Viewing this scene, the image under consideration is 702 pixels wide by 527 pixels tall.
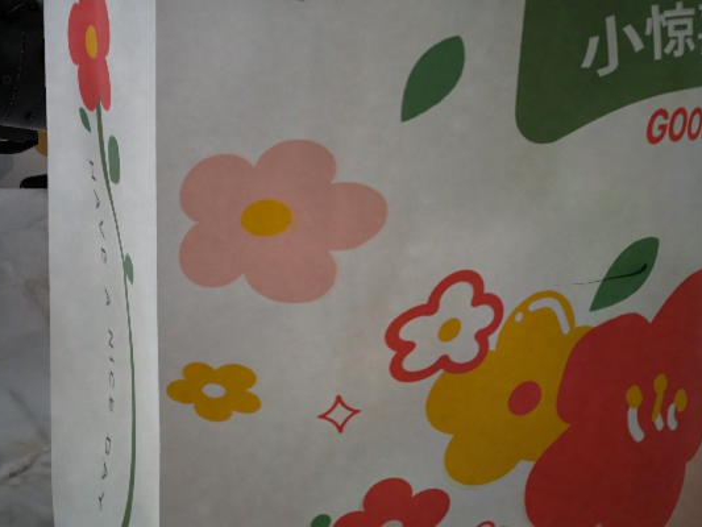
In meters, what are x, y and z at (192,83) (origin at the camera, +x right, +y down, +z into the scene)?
(-0.037, -0.042, 0.323)

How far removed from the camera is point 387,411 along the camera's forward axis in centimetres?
36.5

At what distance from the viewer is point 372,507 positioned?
0.379 metres

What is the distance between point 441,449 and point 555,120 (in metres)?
0.096

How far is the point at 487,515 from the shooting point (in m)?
0.399

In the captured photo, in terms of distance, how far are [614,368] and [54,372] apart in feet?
0.615

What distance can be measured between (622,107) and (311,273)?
9.2 cm

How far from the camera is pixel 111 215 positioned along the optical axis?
39.5cm

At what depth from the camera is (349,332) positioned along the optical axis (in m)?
0.351

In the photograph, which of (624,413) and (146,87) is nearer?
(146,87)

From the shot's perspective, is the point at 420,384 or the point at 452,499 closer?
the point at 420,384

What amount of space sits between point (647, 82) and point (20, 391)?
0.357 meters

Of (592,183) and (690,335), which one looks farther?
(690,335)

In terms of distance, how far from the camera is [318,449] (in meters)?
0.364

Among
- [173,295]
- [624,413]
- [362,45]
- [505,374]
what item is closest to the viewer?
[362,45]

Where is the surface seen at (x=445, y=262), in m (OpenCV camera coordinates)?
(0.024, 0.000, 0.352)

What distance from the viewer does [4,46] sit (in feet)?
1.897

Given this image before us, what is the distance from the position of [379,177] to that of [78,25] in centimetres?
10.5

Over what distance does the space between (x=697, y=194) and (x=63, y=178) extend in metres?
0.190

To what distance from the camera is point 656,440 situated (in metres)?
0.423

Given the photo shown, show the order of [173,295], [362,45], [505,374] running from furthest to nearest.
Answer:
[505,374] → [173,295] → [362,45]

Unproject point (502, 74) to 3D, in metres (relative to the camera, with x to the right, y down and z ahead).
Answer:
(0.037, -0.046, 0.334)

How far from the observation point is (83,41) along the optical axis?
0.380 meters
